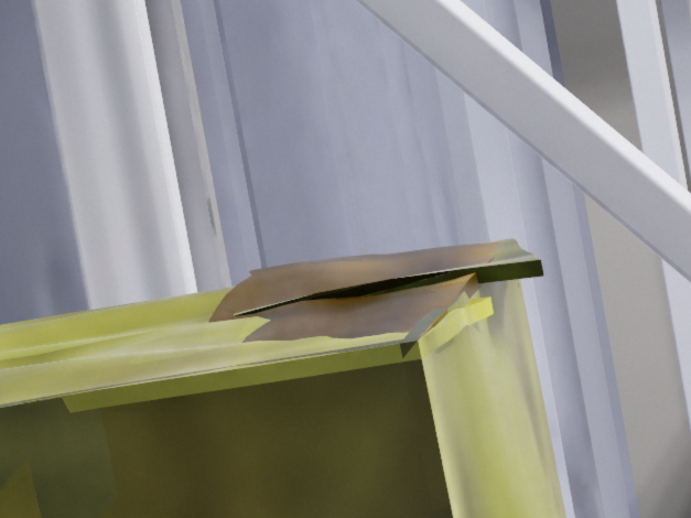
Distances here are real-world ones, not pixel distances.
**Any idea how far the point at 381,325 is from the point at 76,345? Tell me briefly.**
~6.2 cm

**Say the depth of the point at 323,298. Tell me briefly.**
Roughly 38.3 cm.

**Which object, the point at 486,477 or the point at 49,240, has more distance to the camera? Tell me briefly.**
The point at 49,240 is the more distant one.

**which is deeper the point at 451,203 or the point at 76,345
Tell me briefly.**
The farther one is the point at 451,203.

